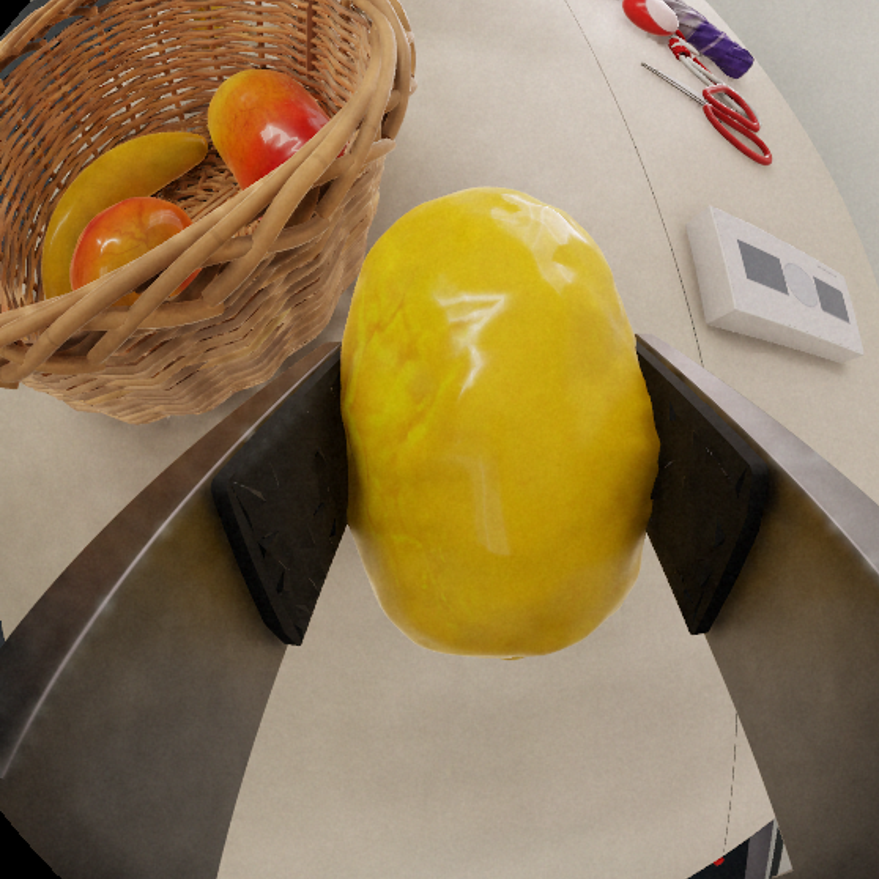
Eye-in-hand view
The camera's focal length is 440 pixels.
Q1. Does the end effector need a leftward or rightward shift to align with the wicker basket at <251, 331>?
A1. Left

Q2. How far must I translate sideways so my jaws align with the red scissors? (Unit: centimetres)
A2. Right 21.7cm

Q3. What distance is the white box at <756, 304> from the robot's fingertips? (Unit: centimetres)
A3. 23.6cm

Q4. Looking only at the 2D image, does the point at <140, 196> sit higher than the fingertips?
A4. Yes

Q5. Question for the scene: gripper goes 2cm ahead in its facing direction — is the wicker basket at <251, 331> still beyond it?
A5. Yes

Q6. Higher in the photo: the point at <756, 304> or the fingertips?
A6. The point at <756, 304>

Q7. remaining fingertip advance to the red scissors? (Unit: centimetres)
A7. 35.1cm

